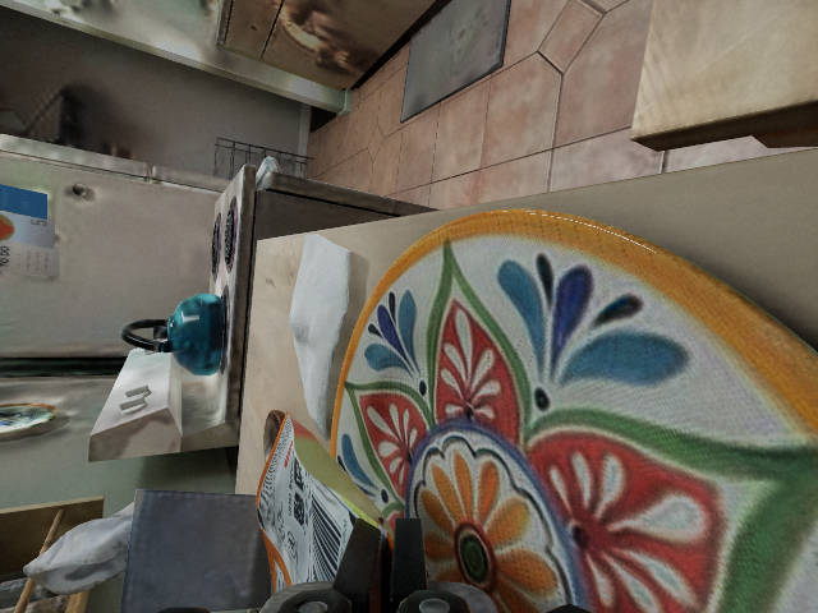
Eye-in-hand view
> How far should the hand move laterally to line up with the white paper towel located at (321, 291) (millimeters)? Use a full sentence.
The horizontal offset in the image from the tool tip to the white paper towel is 67 mm left.
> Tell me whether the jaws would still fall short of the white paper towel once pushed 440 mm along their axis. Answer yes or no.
No.
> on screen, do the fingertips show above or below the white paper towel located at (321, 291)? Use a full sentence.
The fingertips appear below the white paper towel located at (321, 291) in the 2D image.
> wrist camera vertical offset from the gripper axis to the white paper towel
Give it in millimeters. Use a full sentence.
The vertical component of the white paper towel's offset from the gripper axis, in the wrist image, is 109 mm up.
